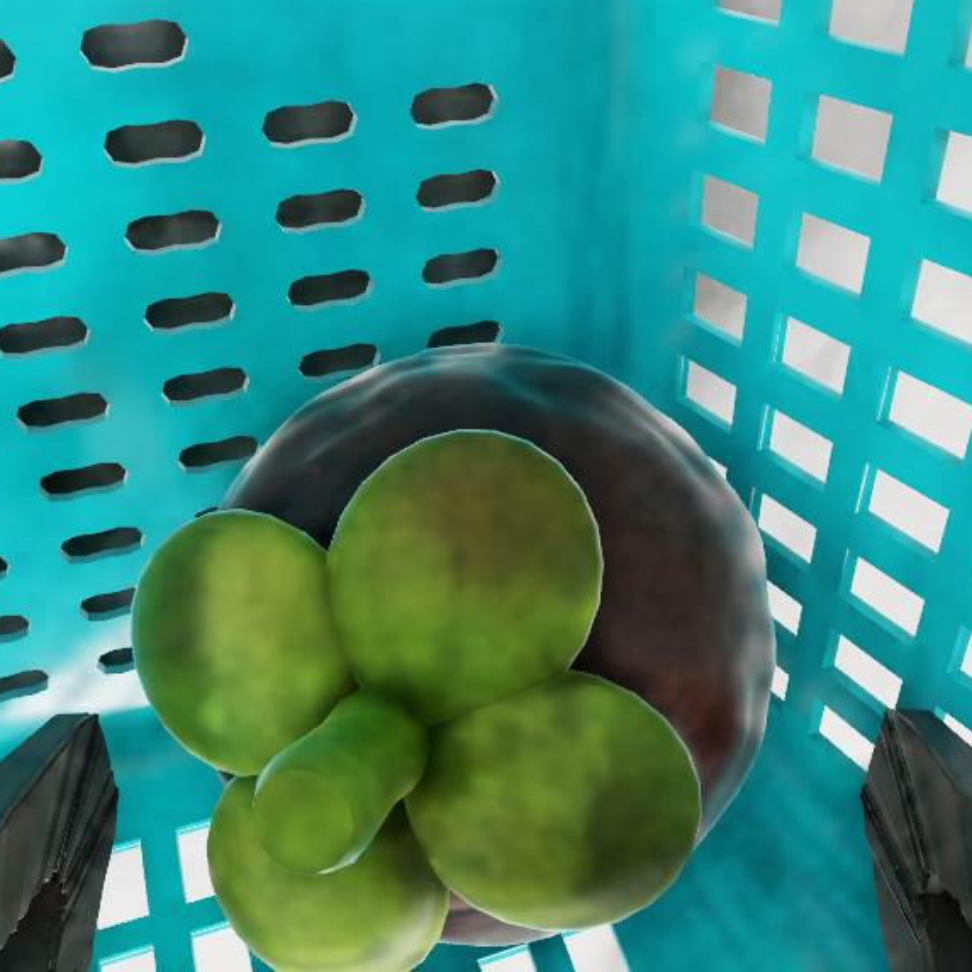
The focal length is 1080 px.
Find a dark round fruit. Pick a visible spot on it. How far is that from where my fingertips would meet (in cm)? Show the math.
Where the fingertips would meet: at (491, 755), depth ≈ 10.7 cm
Dark round fruit: at (418, 560), depth ≈ 7.8 cm
Forward = object depth − fingertip depth = 7.8 − 10.7 = -2.9 cm
Right of the fingertips ≈ -0.5 cm
Down from the fingertips ≈ -2.1 cm
Total distance = √(forward² + right² + down²) = √((-2.9)² + (-0.5)² + (-2.1)²) = 3.6 cm
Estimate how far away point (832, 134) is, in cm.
13.2
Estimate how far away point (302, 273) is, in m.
0.116
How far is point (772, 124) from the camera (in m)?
0.099
